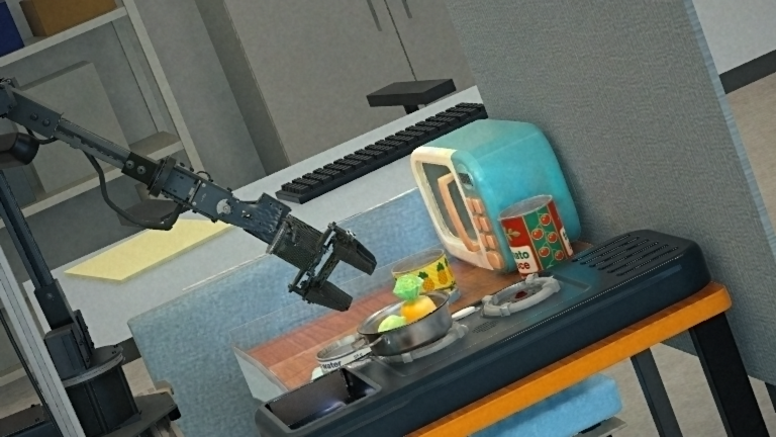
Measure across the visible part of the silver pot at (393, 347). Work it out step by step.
Real size ≈ 10.3 cm
Opposite edges: (351, 343), (449, 310)
Size in pixels = √((449 - 351)² + (343 - 310)²) = 103 px
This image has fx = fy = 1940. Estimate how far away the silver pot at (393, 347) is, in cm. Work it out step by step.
Depth = focal length × real size / size in pixels = 1940 × 10.3 / 103 = 194.0 cm
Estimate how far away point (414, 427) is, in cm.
185.6
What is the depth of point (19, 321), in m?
1.823
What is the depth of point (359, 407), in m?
1.850
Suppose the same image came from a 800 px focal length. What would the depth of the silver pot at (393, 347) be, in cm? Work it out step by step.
Depth = focal length × real size / size in pixels = 800 × 10.3 / 103 = 80.0 cm
